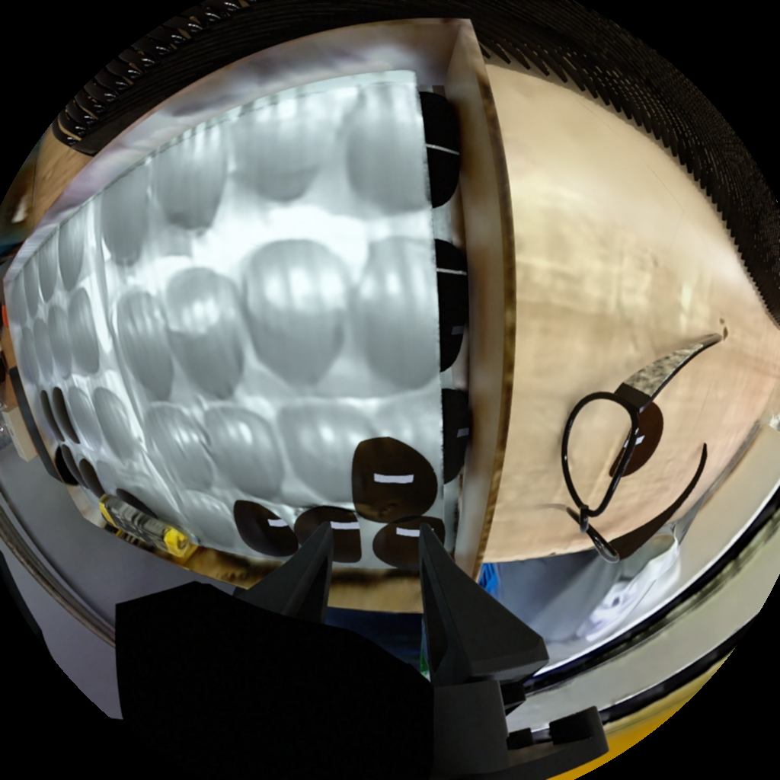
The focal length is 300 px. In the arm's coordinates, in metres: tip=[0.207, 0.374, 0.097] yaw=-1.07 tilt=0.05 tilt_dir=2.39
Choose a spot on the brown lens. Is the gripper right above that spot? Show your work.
Brown lens: at (404, 473)
Spot straight below the gripper: (380, 491)
Error right in the image ≈ 0.012 m
Error up in the image ≈ 0.011 m
Image right, in the arm's axes = (cos(yaw), sin(yaw)) = (cos(-1.07), sin(-1.07)) = (0.480, -0.877)
Image up, in the arm's axes = (-sin(yaw), cos(yaw)) = (0.877, 0.480)
Move = error right × image right + error up × image up = 0.012 × (0.480, -0.877) + 0.011 × (0.877, 0.480) = (0.015, -0.005) m
Goal = tip + move = (0.207, 0.374) + (0.015, -0.005) = (0.222, 0.369) m
Length of the move = √(0.015² + (-0.005)²) = 0.016 m
Lined up (within 0.02 m)? 0.016 < 0.02, so yes
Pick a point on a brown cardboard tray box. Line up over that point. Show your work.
Brown cardboard tray box: at (491, 404)
Spot straight below the gripper: (380, 491)
Error right in the image ≈ 0.043 m
Error up in the image ≈ 0.057 m
Image right, in the arm's axes = (cos(yaw), sin(yaw)) = (cos(-1.07), sin(-1.07)) = (0.480, -0.877)
Image up, in the arm's axes = (-sin(yaw), cos(yaw)) = (0.877, 0.480)
Move = error right × image right + error up × image up = 0.043 × (0.480, -0.877) + 0.057 × (0.877, 0.480) = (0.071, -0.010) m
Goal = tip + move = (0.207, 0.374) + (0.071, -0.010) = (0.278, 0.364) m
Length of the move = √(0.071² + (-0.010)²) = 0.072 m
Lined up already (within 0.02 m)? 0.072 ≥ 0.02, so no
